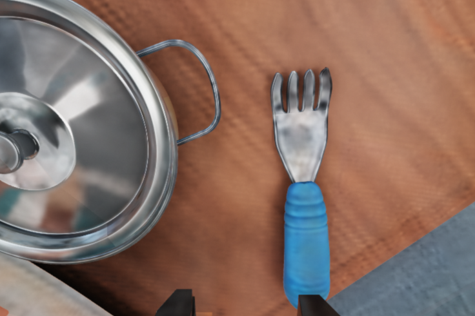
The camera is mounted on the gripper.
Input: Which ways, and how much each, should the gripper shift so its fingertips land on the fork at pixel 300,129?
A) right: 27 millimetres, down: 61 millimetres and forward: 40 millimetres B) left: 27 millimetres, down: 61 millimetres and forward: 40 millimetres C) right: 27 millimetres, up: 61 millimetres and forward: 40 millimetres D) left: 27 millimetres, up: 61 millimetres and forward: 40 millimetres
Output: C)
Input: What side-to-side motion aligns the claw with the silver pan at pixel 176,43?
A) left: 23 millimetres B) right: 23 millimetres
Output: A)
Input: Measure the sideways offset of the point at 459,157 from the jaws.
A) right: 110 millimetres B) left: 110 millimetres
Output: A)
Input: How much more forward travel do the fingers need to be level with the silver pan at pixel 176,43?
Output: 16 millimetres
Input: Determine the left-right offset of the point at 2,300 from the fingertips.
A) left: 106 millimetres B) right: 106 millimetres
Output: A)
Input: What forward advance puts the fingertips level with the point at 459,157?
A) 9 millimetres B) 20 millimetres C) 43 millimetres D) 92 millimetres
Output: C)
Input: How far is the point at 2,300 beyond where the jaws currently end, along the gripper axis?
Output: 13 millimetres
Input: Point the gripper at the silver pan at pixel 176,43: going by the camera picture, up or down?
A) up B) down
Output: A)
